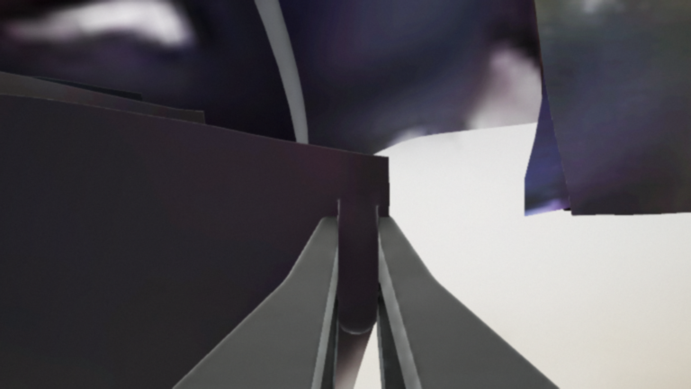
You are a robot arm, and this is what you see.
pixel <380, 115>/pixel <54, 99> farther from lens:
pixel <380, 115>
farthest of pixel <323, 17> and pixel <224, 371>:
pixel <323, 17>
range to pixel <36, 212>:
6 inches
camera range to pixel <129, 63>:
5 inches
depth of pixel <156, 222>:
6 inches
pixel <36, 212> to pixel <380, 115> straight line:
3 inches
